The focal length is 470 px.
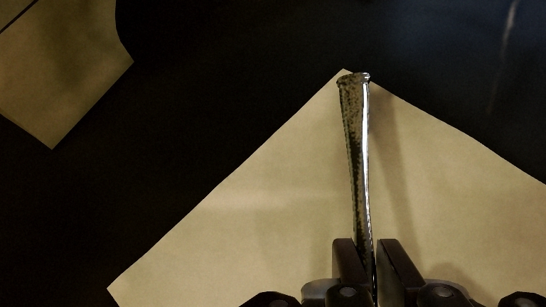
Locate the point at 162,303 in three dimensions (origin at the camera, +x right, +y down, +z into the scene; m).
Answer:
(-0.051, 0.069, 0.215)

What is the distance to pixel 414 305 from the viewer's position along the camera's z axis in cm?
12.7

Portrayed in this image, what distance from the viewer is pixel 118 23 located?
14.27 inches

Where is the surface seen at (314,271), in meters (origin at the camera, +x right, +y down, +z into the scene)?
(0.018, 0.051, 0.202)

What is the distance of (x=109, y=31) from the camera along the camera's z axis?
0.999 feet

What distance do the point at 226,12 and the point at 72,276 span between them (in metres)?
0.19

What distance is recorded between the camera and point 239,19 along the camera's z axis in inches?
12.46

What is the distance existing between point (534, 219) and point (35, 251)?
0.817ft

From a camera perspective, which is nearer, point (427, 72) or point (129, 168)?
point (427, 72)

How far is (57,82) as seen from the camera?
0.950 feet

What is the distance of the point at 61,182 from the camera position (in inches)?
11.27

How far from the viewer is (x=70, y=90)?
0.30m

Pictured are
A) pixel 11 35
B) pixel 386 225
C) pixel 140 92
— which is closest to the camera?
pixel 386 225

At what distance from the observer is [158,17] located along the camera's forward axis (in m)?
0.35

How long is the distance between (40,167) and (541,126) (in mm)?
283

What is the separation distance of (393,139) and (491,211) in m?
0.05

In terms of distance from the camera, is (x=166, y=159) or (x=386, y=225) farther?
(x=166, y=159)
